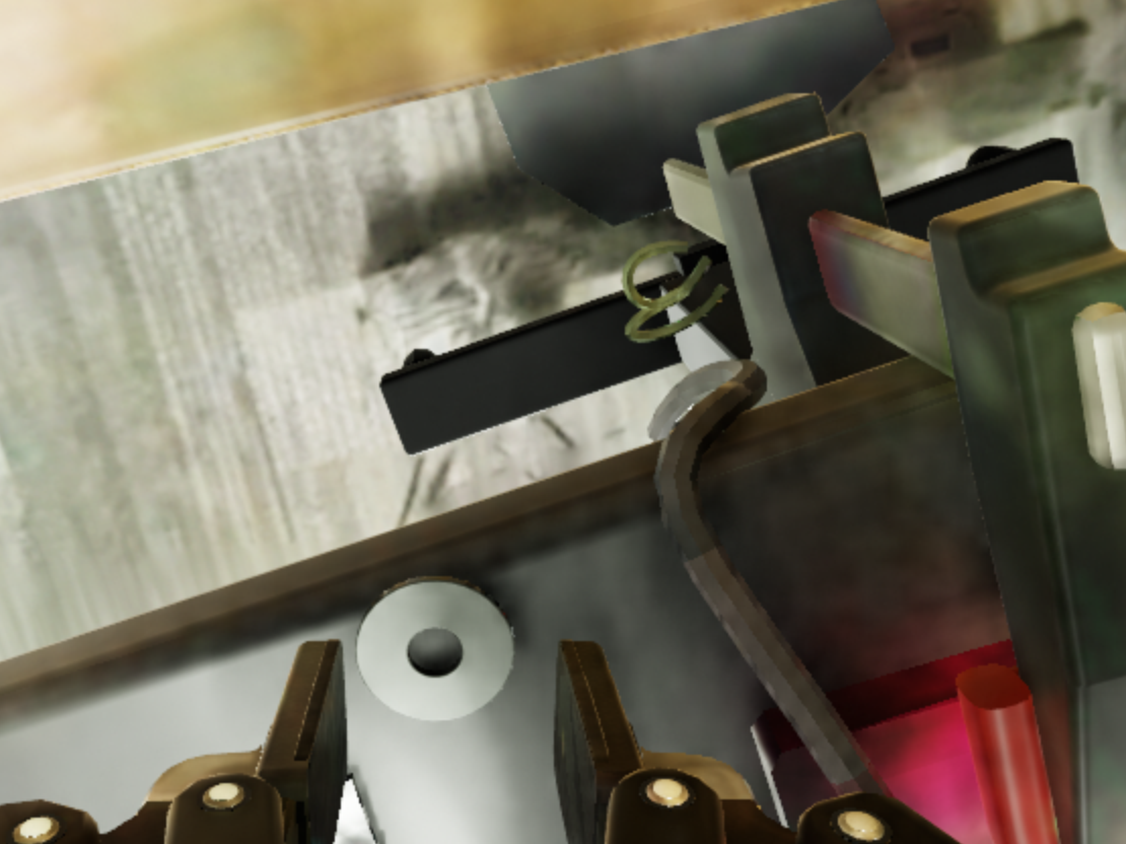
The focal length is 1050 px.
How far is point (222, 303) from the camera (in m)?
0.942
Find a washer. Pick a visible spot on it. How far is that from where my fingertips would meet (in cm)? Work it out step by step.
Where the fingertips would meet: pixel (449, 696), depth ≈ 15.9 cm
Washer: pixel (425, 694), depth ≈ 16.5 cm
Ahead = object depth − fingertip depth = 16.5 − 15.9 = 0.6 cm
Right of the fingertips ≈ -0.4 cm
Down from the fingertips ≈ 0.1 cm
Total distance = √(ahead² + right² + down²) = √(0.6² + (-0.4)² + 0.1²) = 0.7 cm
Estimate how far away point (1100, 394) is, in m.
0.112
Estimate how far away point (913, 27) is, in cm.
87.3
